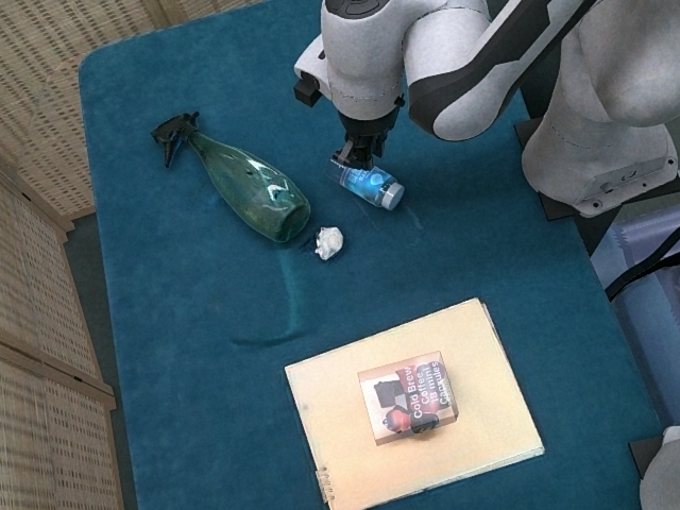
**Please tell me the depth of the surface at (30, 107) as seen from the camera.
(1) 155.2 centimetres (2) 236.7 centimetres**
1

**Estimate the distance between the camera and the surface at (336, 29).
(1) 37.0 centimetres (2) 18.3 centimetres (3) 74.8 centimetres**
3

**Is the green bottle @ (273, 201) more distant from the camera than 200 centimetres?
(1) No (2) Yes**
1

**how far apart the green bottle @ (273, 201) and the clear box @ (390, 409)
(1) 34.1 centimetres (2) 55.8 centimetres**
1

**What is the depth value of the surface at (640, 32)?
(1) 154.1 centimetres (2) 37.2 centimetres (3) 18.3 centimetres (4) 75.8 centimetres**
4

